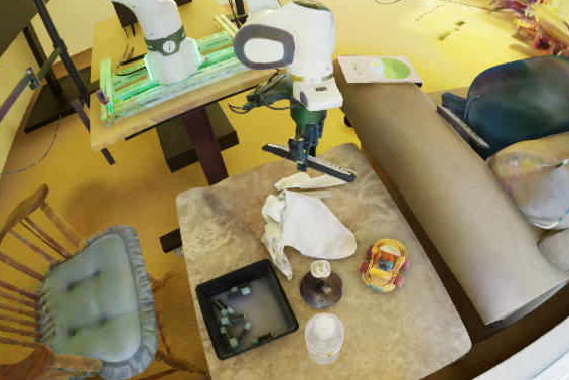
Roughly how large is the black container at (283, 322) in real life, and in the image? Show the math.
Real span ≈ 17.2 cm
Edges: (205, 325), (284, 293)
Span in pixels = sqrt((284 - 205)^2 + (325 - 293)^2) = 85 px
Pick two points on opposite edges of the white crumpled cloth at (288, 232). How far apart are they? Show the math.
Real span ≈ 17.4 cm
Edges: (263, 243), (334, 215)
Span in pixels = sqrt((334 - 263)^2 + (243 - 215)^2) = 76 px
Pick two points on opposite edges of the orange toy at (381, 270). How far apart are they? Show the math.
Real span ≈ 11.3 cm
Edges: (375, 289), (393, 240)
Span in pixels = sqrt((393 - 375)^2 + (289 - 240)^2) = 52 px
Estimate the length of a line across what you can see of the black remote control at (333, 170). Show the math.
Real span ≈ 10.7 cm
Edges: (308, 161), (355, 179)
Span in pixels = sqrt((355 - 308)^2 + (179 - 161)^2) = 50 px
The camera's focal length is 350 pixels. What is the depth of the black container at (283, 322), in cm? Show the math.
Depth = focal length * real span / span in pixels = 350 * 17.2 / 85 = 70.8 cm
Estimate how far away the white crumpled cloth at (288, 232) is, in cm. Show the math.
Depth = focal length * real span / span in pixels = 350 * 17.4 / 76 = 80.1 cm
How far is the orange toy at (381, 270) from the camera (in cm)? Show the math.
Depth = focal length * real span / span in pixels = 350 * 11.3 / 52 = 76.1 cm
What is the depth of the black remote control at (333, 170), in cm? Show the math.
Depth = focal length * real span / span in pixels = 350 * 10.7 / 50 = 74.9 cm
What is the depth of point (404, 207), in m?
1.193
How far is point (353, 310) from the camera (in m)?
0.698
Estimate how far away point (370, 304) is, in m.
0.703
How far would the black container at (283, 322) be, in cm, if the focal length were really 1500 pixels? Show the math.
Depth = focal length * real span / span in pixels = 1500 * 17.2 / 85 = 303.5 cm
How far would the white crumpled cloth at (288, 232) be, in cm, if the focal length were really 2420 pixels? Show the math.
Depth = focal length * real span / span in pixels = 2420 * 17.4 / 76 = 554.1 cm
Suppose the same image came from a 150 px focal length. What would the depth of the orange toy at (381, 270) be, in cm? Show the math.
Depth = focal length * real span / span in pixels = 150 * 11.3 / 52 = 32.6 cm
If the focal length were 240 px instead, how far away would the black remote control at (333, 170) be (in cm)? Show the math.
Depth = focal length * real span / span in pixels = 240 * 10.7 / 50 = 51.4 cm
